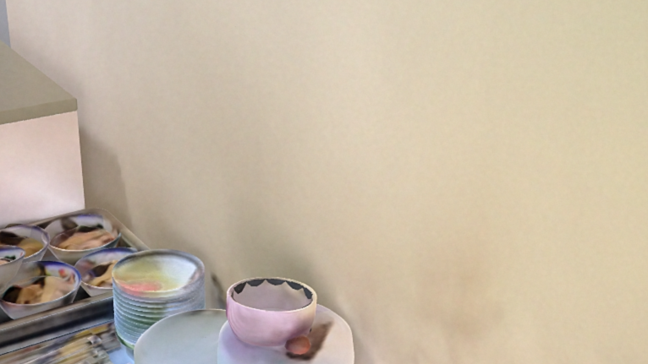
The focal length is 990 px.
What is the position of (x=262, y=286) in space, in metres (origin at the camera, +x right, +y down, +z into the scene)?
(-0.068, 0.116, 1.093)

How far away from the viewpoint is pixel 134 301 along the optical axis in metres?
1.29

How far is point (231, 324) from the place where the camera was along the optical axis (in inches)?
40.77

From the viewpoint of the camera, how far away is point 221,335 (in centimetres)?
106.2

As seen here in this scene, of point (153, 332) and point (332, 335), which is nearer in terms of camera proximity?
point (332, 335)

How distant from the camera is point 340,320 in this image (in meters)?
1.08

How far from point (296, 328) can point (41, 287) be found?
0.54 meters

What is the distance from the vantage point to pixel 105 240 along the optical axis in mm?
1552

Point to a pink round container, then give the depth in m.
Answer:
(248, 324), 1.017 m

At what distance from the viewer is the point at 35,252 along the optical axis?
1.51 meters

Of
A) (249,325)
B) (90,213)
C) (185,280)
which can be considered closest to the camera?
(249,325)

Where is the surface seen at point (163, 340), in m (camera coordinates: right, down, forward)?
(-0.198, 0.196, 1.213)

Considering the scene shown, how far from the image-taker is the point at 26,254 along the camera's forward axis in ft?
4.93

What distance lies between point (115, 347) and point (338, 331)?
0.43 metres

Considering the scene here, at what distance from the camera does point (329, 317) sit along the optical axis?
3.546ft

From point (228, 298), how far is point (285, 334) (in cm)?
7.2

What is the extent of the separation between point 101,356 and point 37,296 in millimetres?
142

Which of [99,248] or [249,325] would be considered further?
[99,248]
